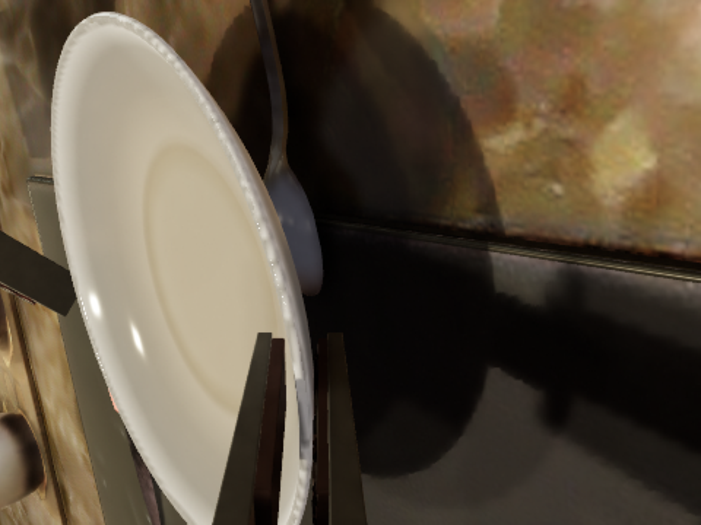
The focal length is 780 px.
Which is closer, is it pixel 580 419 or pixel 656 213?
pixel 656 213

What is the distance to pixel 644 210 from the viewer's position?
0.170m

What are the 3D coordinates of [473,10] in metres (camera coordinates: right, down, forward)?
(0.030, -0.061, 0.191)

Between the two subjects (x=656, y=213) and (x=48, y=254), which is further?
(x=48, y=254)

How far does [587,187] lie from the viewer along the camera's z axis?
0.587ft

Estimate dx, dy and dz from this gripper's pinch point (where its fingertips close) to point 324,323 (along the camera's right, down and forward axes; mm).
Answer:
(3, -6, 78)

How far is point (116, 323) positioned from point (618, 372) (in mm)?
183

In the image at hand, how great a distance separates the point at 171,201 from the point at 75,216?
0.191ft

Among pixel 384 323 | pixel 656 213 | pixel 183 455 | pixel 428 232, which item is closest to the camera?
pixel 656 213

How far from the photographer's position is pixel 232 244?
0.704 ft

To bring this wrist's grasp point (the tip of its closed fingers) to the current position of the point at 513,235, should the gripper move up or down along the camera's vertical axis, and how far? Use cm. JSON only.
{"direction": "up", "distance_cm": 3.3}

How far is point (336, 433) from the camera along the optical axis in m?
0.148

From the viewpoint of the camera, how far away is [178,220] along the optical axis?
24.1cm

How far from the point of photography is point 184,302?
0.835 feet

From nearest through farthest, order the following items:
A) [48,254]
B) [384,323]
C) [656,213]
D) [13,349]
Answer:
[656,213] → [384,323] → [48,254] → [13,349]

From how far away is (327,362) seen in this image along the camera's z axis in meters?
0.172

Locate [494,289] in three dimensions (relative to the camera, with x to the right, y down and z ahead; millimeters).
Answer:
(36, 7, 201)

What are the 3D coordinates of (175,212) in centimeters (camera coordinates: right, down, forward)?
(-5.4, -1.6, 24.1)

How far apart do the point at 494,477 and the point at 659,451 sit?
2.17 inches

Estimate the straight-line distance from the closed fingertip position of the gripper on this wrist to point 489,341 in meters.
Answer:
0.053

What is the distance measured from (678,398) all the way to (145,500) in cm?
35.9

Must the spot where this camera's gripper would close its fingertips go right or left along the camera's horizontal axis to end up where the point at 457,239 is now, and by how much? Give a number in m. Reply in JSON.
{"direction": "right", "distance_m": 0.040}

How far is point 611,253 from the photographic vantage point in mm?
176

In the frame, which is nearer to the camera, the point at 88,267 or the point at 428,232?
the point at 428,232

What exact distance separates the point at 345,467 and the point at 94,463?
0.439 m

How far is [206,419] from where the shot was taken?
26.0 cm

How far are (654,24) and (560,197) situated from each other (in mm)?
44
